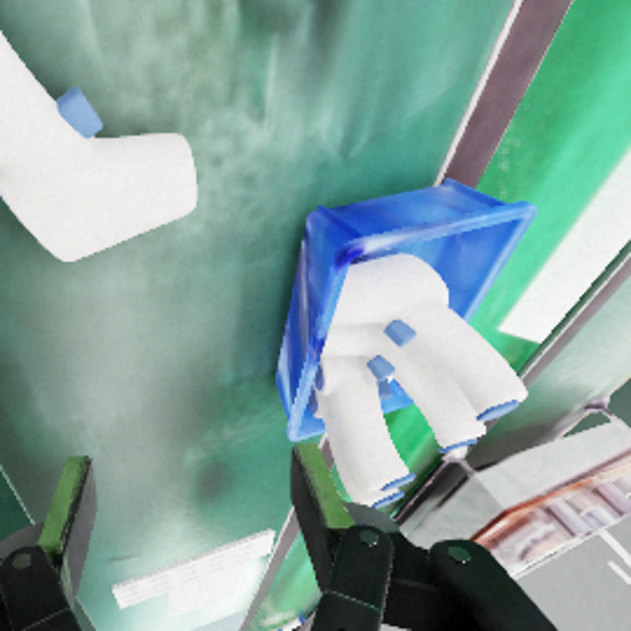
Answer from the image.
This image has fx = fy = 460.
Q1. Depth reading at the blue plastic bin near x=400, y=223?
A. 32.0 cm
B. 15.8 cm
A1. A

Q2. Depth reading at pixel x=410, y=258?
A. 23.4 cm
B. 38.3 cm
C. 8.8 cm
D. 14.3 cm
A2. B

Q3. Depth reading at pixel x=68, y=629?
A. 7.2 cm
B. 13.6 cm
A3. A

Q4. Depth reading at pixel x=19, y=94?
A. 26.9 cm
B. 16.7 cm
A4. B

